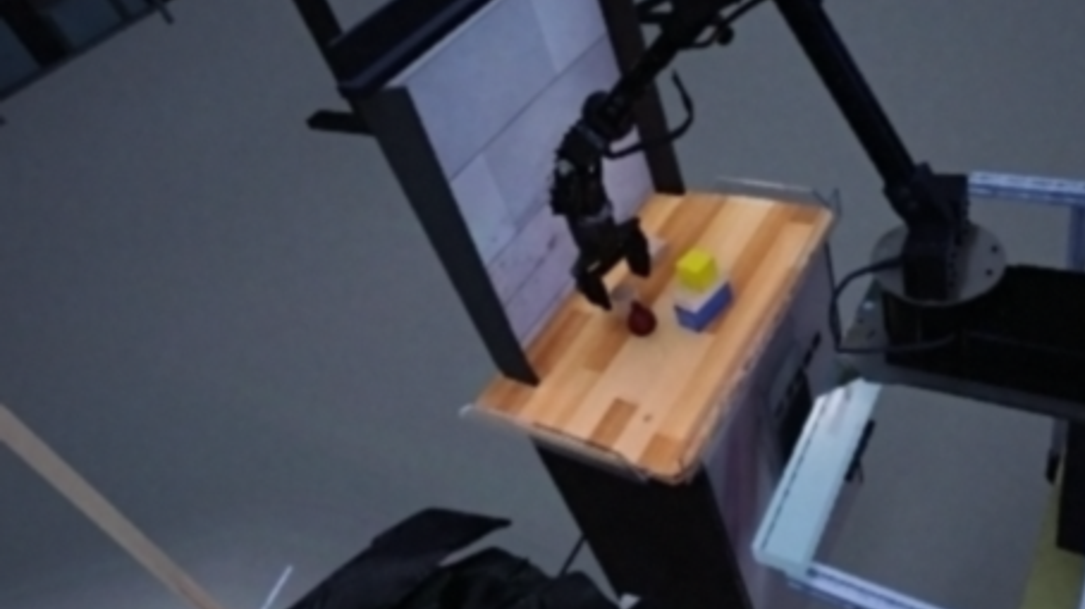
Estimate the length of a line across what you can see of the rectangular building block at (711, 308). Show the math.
Real size: about 6.3 cm
Edges: (679, 323), (731, 299)
Size in the image = sqrt((731 - 679)^2 + (323 - 299)^2) = 57 px
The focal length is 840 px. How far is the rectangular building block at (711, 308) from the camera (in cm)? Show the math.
Distance from the camera = focal length * real size / size in the image = 840 * 6.3 / 57 = 92.8 cm
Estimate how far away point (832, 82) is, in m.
0.61
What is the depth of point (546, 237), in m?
0.94
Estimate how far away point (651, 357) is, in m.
0.87
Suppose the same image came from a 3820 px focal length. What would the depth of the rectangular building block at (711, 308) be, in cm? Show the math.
Distance from the camera = focal length * real size / size in the image = 3820 * 6.3 / 57 = 422.2 cm
